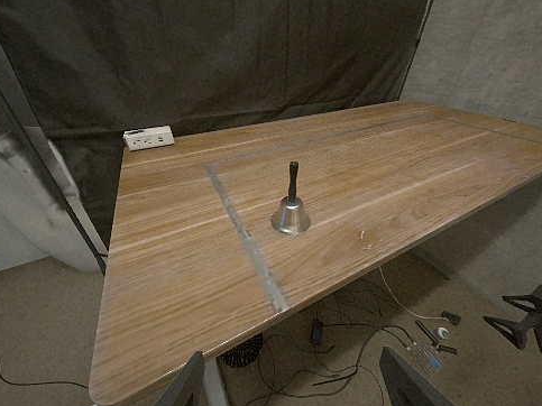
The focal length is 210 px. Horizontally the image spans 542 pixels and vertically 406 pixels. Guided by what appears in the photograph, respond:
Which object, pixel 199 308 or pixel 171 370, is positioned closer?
pixel 171 370

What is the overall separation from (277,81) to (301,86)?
11.9 centimetres

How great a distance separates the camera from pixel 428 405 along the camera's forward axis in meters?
0.073

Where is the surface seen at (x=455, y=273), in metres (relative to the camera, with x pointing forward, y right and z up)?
(1.269, 1.138, -0.432)

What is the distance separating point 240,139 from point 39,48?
1.859 feet

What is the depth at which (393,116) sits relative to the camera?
96.2 centimetres

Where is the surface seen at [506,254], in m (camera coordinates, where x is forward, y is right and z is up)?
(1.027, 1.181, -0.255)

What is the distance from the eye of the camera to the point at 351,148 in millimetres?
676

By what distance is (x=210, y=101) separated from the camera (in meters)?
0.781

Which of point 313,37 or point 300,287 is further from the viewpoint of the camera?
point 313,37

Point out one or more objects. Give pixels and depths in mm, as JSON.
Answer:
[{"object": "handbell", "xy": [294, 221], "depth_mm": 372}, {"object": "white power outlet box", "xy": [155, 137], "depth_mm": 679}]

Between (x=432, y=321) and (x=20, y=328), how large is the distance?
2.124 metres

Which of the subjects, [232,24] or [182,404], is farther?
[232,24]

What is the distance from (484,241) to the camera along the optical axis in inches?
43.13

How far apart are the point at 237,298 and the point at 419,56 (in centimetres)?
152.4

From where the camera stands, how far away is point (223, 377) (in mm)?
901

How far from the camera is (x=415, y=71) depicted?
116.4cm

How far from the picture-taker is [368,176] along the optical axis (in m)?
0.535
